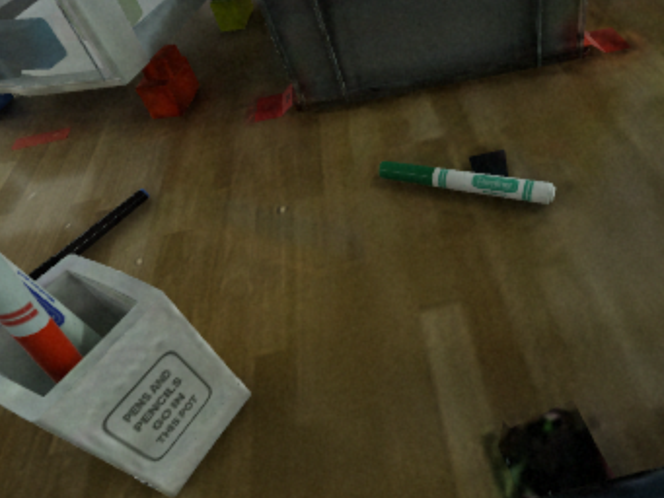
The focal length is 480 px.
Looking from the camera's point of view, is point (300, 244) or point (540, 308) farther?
point (300, 244)

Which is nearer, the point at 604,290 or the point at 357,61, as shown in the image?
the point at 604,290

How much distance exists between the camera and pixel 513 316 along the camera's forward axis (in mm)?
277

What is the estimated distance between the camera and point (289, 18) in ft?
1.477

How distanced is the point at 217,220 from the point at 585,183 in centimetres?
28.9

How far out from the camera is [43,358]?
219 mm

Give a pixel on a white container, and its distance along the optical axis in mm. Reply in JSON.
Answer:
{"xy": [129, 386], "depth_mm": 220}

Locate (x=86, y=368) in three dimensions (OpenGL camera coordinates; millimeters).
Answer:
(-93, -49, -205)

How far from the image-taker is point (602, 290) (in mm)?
271

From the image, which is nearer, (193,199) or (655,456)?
(655,456)

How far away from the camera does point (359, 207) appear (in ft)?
1.268

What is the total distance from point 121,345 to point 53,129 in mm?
464

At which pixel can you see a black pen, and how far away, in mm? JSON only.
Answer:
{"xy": [121, 209], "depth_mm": 444}

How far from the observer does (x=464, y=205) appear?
1.174 ft

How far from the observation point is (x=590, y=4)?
534 millimetres

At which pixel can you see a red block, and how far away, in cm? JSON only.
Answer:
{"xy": [166, 92], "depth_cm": 54.0}

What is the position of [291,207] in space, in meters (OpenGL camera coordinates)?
(-0.028, 0.029, -0.407)

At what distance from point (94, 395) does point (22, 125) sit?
51.1cm

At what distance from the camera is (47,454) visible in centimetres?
29.9

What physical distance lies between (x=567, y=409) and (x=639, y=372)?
1.84 inches
